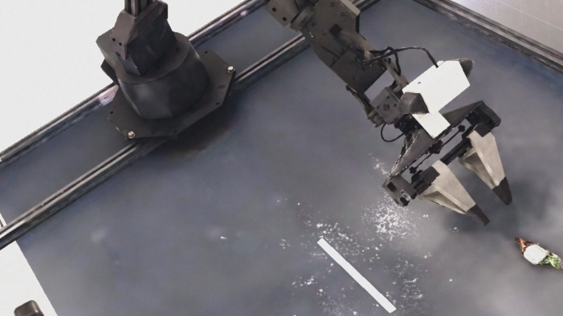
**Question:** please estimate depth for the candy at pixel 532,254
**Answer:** 868 mm

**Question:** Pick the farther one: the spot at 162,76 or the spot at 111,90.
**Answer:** The spot at 111,90

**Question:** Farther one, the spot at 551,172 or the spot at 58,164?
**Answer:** The spot at 58,164

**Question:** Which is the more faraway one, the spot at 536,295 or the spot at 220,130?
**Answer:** The spot at 220,130

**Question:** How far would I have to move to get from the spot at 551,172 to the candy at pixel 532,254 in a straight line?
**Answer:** 138 mm

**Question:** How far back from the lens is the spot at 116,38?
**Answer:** 1098 mm

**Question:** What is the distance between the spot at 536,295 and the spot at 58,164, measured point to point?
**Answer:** 772 mm

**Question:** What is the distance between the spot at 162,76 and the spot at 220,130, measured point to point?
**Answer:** 127 mm

